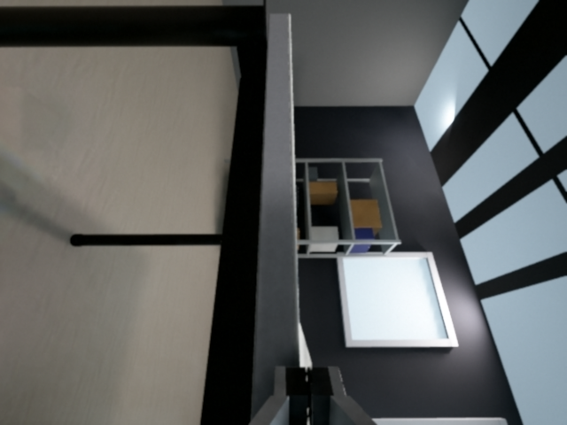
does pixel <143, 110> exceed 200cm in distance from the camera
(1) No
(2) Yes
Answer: (1)
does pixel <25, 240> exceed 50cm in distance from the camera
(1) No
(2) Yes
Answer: (2)
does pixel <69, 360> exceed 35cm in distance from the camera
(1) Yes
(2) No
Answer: (1)
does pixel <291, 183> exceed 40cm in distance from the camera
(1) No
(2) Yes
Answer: (1)
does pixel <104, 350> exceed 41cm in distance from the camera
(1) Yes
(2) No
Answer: (1)
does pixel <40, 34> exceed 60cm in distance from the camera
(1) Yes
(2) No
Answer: (2)
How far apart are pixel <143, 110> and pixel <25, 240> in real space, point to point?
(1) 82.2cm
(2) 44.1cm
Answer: (1)
